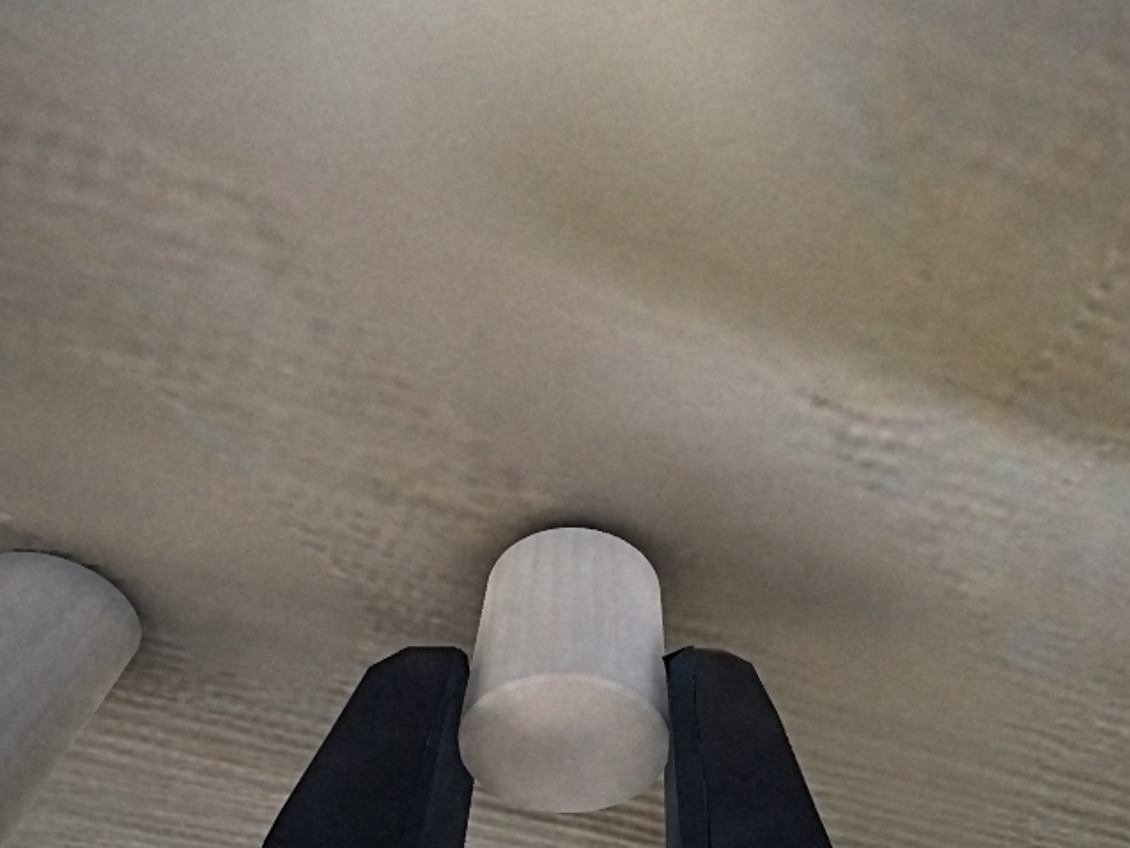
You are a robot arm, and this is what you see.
Input: The short light wooden cylinder near (567,746): how wide in m? Return JSON.
Output: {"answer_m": 0.027}
Input: Distance of the short light wooden cylinder near (567,746) from the lens in m? Return JSON.
Output: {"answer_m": 0.104}
Input: Please estimate the real-world length of the short light wooden cylinder near (567,746), taking its longest visible dimension. Use m. Return JSON.
Output: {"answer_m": 0.040}
